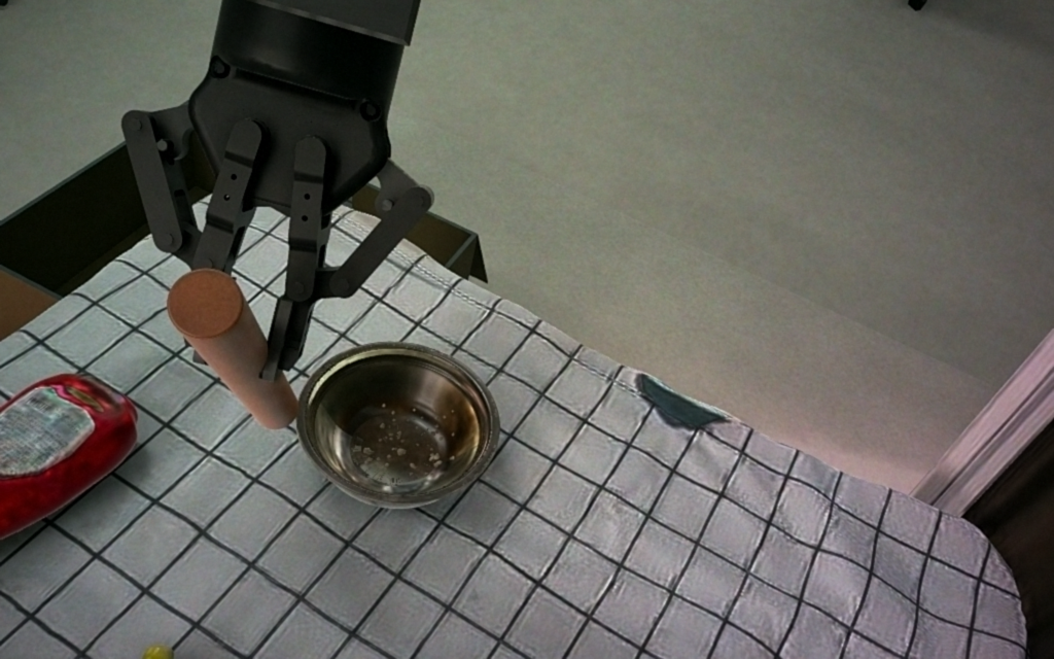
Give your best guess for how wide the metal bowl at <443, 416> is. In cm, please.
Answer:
about 13.3 cm
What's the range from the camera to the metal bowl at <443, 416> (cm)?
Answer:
about 67.2 cm
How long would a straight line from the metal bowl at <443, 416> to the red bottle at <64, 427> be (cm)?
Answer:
about 24.1 cm
